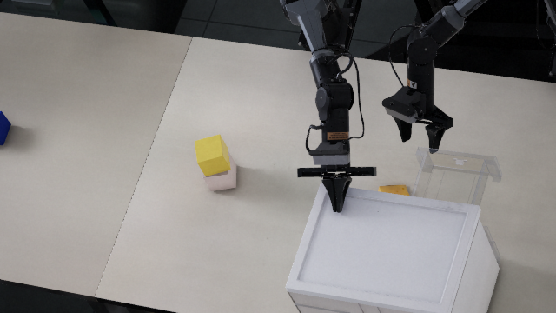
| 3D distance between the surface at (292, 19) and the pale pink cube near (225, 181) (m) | 0.5 |
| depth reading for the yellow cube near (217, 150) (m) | 4.5 |
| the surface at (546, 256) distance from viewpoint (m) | 4.3 |
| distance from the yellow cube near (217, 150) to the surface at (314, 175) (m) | 0.4 |
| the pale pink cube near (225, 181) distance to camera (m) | 4.5 |
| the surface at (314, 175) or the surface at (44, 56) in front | surface at (314, 175) |
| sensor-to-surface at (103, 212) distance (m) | 4.6 |
